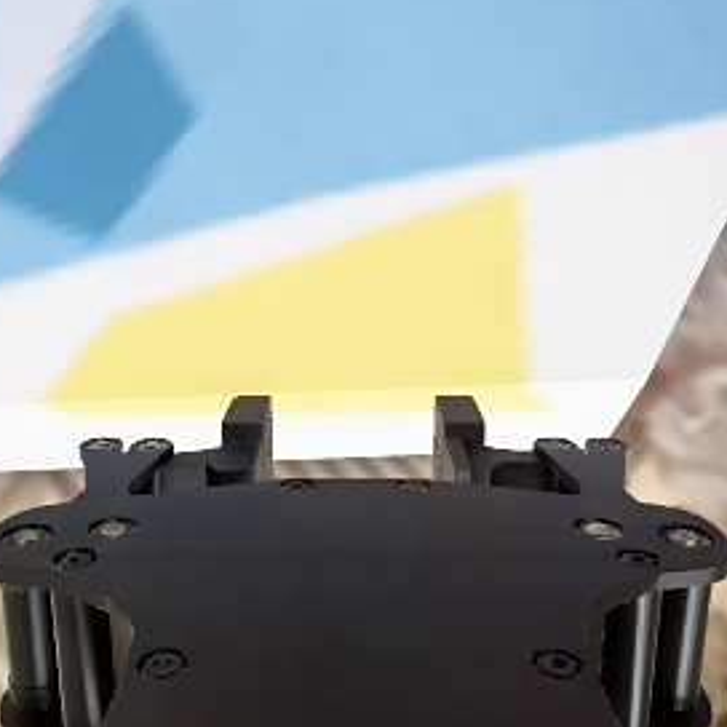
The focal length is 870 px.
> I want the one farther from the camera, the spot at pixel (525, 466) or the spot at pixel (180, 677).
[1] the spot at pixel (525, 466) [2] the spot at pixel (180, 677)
1
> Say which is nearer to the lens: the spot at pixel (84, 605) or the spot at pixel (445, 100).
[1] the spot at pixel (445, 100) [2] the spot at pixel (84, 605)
2
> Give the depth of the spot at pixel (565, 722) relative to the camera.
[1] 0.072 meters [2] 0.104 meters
1
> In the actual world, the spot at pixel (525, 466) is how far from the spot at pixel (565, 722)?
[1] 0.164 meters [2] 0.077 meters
2
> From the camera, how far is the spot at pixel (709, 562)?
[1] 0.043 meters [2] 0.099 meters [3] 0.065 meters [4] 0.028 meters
2
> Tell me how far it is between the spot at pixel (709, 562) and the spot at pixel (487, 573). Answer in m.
0.026 meters
